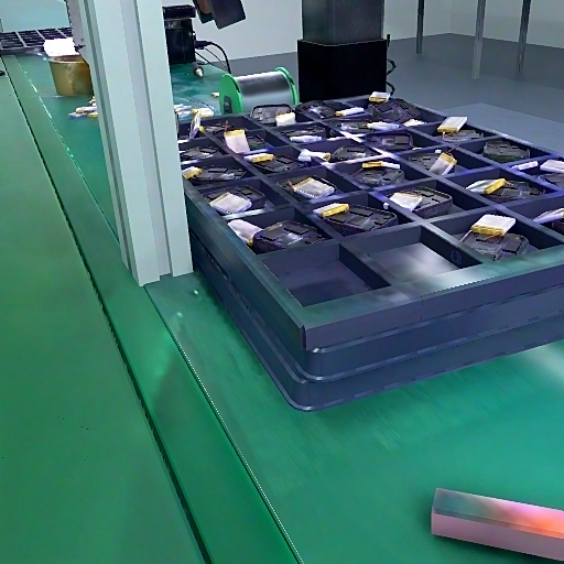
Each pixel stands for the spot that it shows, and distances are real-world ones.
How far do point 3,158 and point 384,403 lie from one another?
64.3 cm

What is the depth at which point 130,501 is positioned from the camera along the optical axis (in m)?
0.29

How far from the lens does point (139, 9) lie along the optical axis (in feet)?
1.31

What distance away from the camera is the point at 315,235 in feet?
1.38

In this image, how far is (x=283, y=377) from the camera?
34.9 centimetres

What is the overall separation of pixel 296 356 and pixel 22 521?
0.15 m

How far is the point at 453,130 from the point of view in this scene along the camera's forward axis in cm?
61.1

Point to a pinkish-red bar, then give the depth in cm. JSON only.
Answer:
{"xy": [524, 527], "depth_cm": 24.6}

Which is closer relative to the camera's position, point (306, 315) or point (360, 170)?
point (306, 315)

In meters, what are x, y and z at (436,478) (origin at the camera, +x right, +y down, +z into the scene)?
(0.068, 0.087, 0.290)

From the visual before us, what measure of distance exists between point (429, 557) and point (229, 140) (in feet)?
1.40

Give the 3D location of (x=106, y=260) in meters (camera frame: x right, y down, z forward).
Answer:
(-0.137, -0.017, 0.514)

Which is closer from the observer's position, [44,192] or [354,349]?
[354,349]

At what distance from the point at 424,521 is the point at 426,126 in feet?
1.45

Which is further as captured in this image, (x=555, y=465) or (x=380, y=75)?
(x=380, y=75)

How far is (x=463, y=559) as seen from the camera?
0.25 metres

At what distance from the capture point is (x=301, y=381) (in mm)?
332

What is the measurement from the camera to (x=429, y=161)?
53.9 cm
